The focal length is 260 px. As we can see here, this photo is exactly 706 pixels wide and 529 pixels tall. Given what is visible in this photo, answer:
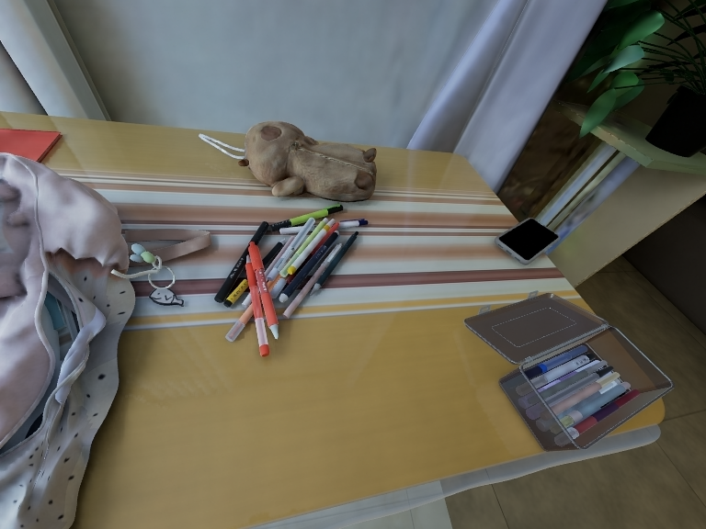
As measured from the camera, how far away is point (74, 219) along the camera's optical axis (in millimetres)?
282

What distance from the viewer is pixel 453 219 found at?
1.737 feet

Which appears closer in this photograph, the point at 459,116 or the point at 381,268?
the point at 381,268

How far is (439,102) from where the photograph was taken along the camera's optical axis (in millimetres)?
654

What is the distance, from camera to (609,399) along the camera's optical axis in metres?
0.310

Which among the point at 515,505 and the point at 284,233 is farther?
the point at 515,505

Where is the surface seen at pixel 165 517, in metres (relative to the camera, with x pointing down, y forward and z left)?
(0.195, 0.203, 0.144)

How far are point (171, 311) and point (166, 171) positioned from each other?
0.988 ft

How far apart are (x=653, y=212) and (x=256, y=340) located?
1.219m

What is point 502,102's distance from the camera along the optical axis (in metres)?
0.624

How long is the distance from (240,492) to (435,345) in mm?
248

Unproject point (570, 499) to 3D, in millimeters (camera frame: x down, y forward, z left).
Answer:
(799, 895, -740)

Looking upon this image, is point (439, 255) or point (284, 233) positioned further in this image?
point (439, 255)

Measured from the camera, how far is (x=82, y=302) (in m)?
0.254

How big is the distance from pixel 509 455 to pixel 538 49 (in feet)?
2.360

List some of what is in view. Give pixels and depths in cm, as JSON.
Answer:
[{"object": "red click pen", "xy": [258, 270], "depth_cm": 33.5}, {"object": "brown plush animal", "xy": [324, 164], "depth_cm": 47.7}, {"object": "translucent pencil box", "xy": [550, 326], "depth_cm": 35.6}, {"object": "black phone", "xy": [531, 242], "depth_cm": 50.7}, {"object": "keychain charm", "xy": [168, 298], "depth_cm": 31.3}]

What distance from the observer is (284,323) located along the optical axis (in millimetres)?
322

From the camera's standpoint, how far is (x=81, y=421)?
21.7cm
